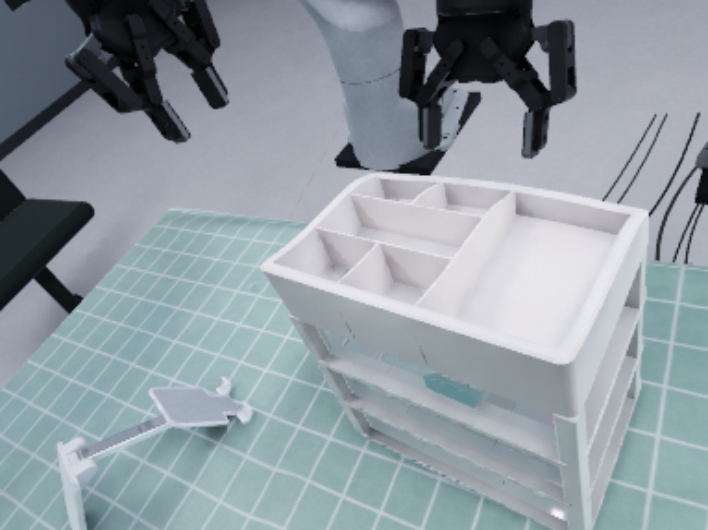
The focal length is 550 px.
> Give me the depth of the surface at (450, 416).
Around 394 millimeters.
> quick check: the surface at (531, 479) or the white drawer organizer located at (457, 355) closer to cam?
That would be the white drawer organizer located at (457, 355).
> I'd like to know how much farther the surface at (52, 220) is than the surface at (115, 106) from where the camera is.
Around 1179 millimeters deeper.
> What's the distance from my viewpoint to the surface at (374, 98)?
About 767 millimeters.
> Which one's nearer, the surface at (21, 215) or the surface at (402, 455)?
The surface at (402, 455) is the nearer one.
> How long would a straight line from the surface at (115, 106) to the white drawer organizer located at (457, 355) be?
That's roughly 328 millimeters.
